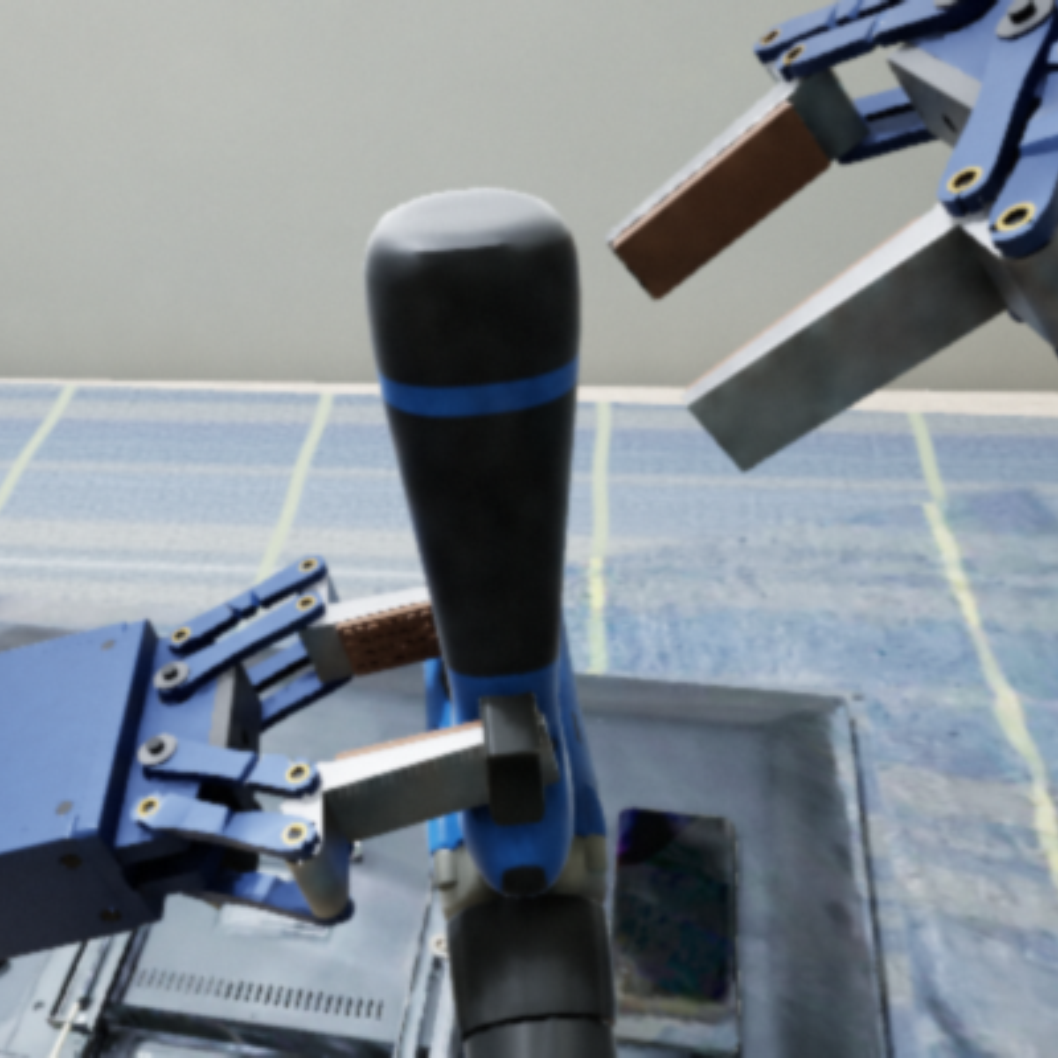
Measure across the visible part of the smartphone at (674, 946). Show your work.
Real size ≈ 15.5 cm
Edge pixels: (672, 812), (677, 1049)
Apparent size = √((677 − 672)² + (1049 − 812)²) = 237 px
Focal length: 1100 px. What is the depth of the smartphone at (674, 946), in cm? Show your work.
Distance from the camera = focal length × real size ÷ apparent size = 1100 × 15.5 ÷ 237 = 71.9 cm
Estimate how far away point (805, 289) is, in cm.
112.9
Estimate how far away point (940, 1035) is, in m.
0.68
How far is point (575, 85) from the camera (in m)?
1.02
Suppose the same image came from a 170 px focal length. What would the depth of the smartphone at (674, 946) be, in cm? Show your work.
Distance from the camera = focal length × real size ÷ apparent size = 170 × 15.5 ÷ 237 = 11.1 cm
